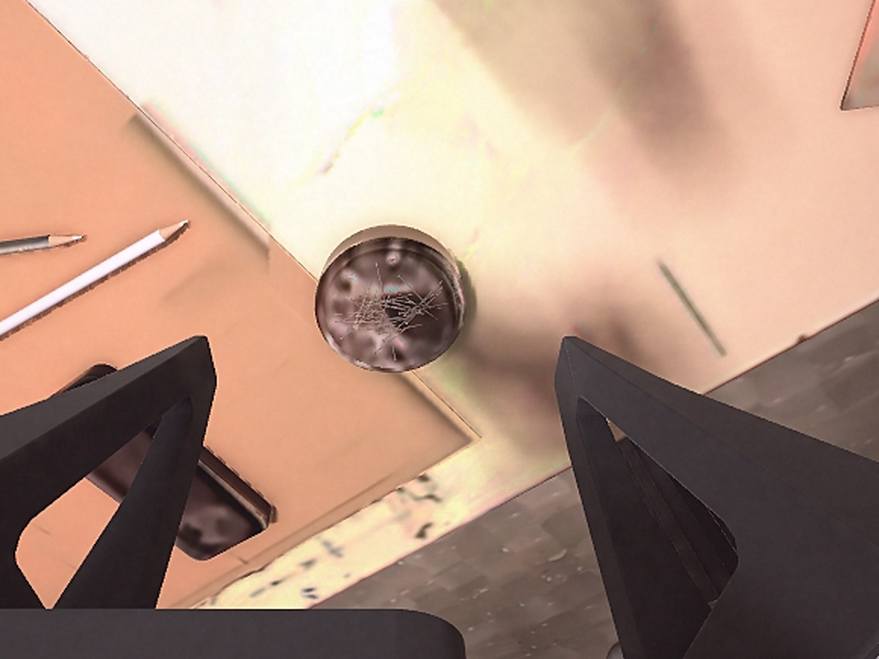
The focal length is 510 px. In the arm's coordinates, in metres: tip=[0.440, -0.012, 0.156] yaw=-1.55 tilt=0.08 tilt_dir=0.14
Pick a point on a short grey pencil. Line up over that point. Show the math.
Short grey pencil: pixel (2, 246)
Spot straight below the gripper: (393, 177)
Gap right in the picture ~ -0.217 m
Gap up in the picture ~ -0.036 m
Picture right, in the arm's axes = (cos(yaw), sin(yaw)) = (cos(-1.55), sin(-1.55)) = (0.021, -1.000)
Picture up, in the arm's axes = (-sin(yaw), cos(yaw)) = (1.000, 0.021)
Move = gap right * picture right + gap up * picture up = -0.217 * (0.021, -1.000) + (-0.036) * (1.000, 0.021) = (-0.041, 0.216) m
Goal = tip + move = (0.440, -0.012) + (-0.041, 0.216) = (0.399, 0.204) m
Distance to move = sqrt((-0.041)**2 + 0.216**2) = 0.220 m
Lined up to begin with (within 0.02 m)? 0.220 >= 0.02, so no
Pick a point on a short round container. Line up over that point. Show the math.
Short round container: pixel (379, 276)
Spot straight below the gripper: (393, 177)
Gap right in the picture ~ -0.007 m
Gap up in the picture ~ -0.045 m
Picture right, in the arm's axes = (cos(yaw), sin(yaw)) = (cos(-1.55), sin(-1.55)) = (0.021, -1.000)
Picture up, in the arm's axes = (-sin(yaw), cos(yaw)) = (1.000, 0.021)
Move = gap right * picture right + gap up * picture up = -0.007 * (0.021, -1.000) + (-0.045) * (1.000, 0.021) = (-0.045, 0.006) m
Goal = tip + move = (0.440, -0.012) + (-0.045, 0.006) = (0.395, -0.006) m
Distance to move = sqrt((-0.045)**2 + 0.006**2) = 0.045 m
Lined up to begin with (within 0.02 m)? 0.045 >= 0.02, so no
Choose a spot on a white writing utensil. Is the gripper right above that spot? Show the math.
White writing utensil: pixel (146, 241)
Spot straight below the gripper: (393, 177)
Gap right in the picture ~ -0.136 m
Gap up in the picture ~ -0.033 m
Picture right, in the arm's axes = (cos(yaw), sin(yaw)) = (cos(-1.55), sin(-1.55)) = (0.021, -1.000)
Picture up, in the arm's axes = (-sin(yaw), cos(yaw)) = (1.000, 0.021)
Move = gap right * picture right + gap up * picture up = -0.136 * (0.021, -1.000) + (-0.033) * (1.000, 0.021) = (-0.036, 0.135) m
Goal = tip + move = (0.440, -0.012) + (-0.036, 0.135) = (0.404, 0.123) m
Distance to move = sqrt((-0.036)**2 + 0.135**2) = 0.140 m
Lined up (within 0.02 m)? 0.140 >= 0.02, so no
